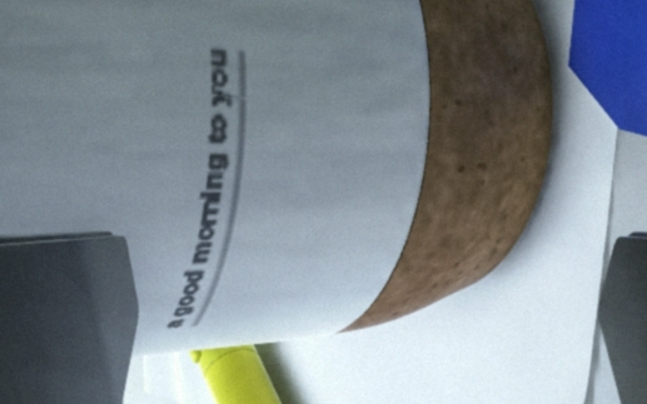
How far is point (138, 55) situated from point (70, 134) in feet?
0.05

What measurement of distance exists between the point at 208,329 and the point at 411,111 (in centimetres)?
4.8

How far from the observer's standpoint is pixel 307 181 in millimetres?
152

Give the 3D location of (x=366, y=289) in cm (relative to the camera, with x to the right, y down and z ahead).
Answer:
(0.7, 1.5, 17.1)

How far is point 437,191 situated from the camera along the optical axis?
16.5 centimetres

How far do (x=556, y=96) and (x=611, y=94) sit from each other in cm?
1.4

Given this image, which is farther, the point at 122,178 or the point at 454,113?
the point at 454,113

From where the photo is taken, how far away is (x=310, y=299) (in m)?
0.17

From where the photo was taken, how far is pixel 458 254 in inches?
6.96

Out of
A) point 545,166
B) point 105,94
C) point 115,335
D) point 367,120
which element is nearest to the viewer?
point 115,335

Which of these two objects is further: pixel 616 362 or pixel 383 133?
pixel 383 133

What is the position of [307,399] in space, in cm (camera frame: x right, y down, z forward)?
(-0.4, 5.2, 26.9)

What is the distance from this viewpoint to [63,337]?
81 mm

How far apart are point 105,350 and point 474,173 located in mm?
89

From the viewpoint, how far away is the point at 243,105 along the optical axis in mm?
144

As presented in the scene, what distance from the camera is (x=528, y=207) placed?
7.26 inches

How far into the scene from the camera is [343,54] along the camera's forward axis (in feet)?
0.50

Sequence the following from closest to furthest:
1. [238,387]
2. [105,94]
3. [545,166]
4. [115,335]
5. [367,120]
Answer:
[115,335], [105,94], [367,120], [545,166], [238,387]

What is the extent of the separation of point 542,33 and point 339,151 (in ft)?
0.17

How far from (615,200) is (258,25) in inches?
2.71

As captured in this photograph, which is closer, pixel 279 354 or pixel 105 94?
pixel 105 94

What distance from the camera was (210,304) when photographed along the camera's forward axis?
158 millimetres

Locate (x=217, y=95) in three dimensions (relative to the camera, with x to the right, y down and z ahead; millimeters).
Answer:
(-15, -15, 142)
